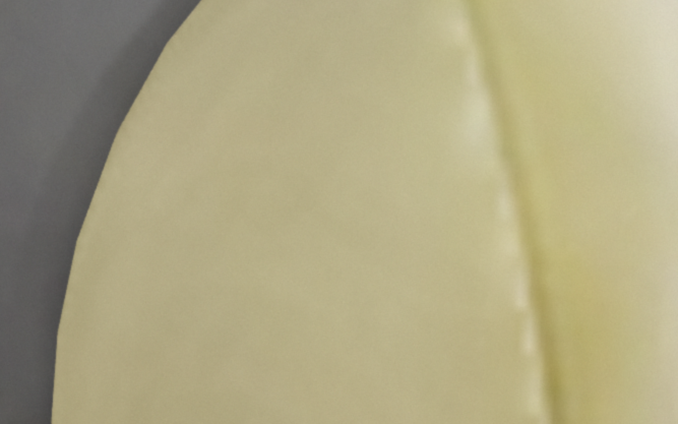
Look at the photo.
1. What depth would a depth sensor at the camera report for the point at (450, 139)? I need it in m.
0.078 m
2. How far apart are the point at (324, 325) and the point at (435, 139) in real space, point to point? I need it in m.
0.014 m
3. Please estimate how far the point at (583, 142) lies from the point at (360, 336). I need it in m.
0.018 m
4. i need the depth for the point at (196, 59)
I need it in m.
0.079 m
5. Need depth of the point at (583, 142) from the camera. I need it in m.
0.077 m
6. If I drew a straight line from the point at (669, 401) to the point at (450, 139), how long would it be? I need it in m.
0.022 m
